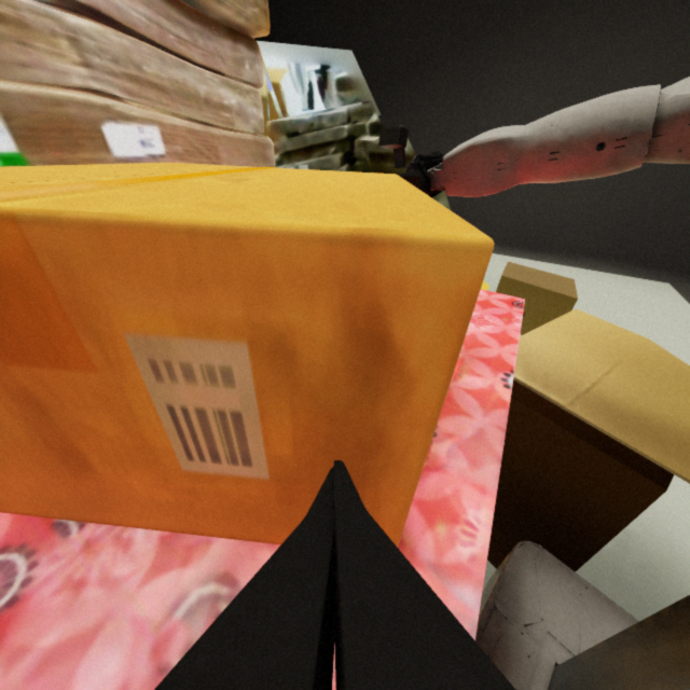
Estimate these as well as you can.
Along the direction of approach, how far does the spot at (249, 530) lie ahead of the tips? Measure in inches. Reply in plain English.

The forward offset of the spot at (249, 530) from the gripper's fingertips along the gripper's axis is 2.8 inches.

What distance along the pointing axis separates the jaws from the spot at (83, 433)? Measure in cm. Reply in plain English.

The spot at (83, 433) lies ahead of the gripper tips, along the gripper axis, by 5.5 centimeters.

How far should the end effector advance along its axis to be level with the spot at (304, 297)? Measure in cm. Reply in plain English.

In the gripper's forward direction, the gap from the tips to the spot at (304, 297) measures 2.2 centimeters.

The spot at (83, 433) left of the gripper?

yes

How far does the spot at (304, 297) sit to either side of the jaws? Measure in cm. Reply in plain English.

Seen from the wrist camera, the spot at (304, 297) is offset from the fingertips by 1.2 centimeters left.

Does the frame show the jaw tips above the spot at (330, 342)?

No.

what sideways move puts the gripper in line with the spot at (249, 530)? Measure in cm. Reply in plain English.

The sideways correction needed to align the end effector with the spot at (249, 530) is 6.6 centimeters left.

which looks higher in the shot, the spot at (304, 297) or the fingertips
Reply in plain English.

In the shot, the spot at (304, 297) appears higher than the fingertips.

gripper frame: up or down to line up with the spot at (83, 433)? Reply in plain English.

To aim directly at the spot at (83, 433), the end effector must shift, in its own frame, down.

